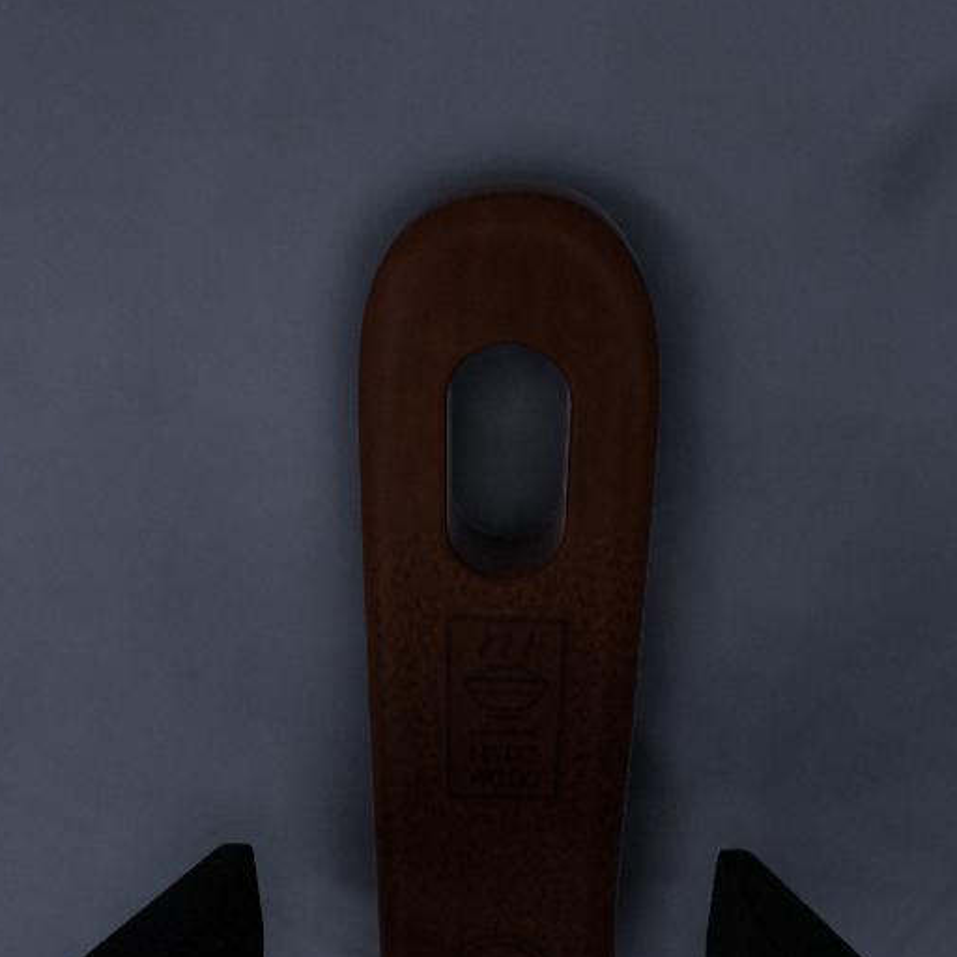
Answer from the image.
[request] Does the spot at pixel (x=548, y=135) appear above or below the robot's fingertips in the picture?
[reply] above
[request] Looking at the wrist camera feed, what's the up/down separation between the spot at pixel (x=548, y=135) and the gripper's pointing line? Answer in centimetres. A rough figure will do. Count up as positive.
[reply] +7
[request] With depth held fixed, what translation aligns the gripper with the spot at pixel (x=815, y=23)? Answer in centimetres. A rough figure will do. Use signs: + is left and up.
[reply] -3, +8
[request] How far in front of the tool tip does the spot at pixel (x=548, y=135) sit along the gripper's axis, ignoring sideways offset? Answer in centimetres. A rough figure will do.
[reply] 1
